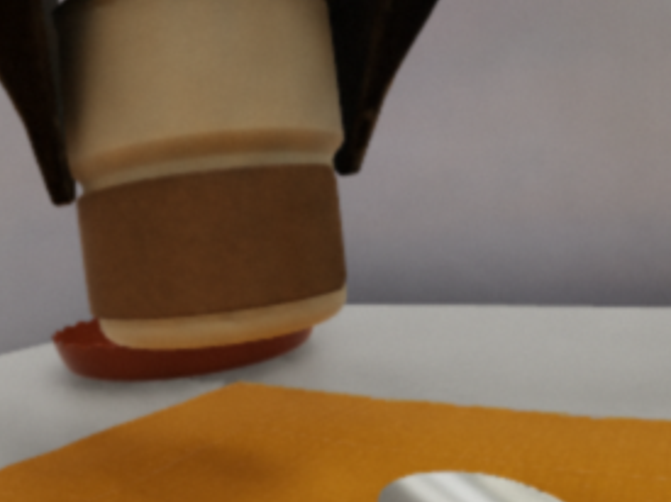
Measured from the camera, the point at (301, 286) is 12.4 cm away.
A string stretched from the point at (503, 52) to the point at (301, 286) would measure 42.8 cm.
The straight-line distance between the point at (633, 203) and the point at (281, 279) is 40.3 cm.
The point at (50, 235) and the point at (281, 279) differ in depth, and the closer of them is the point at (281, 279).
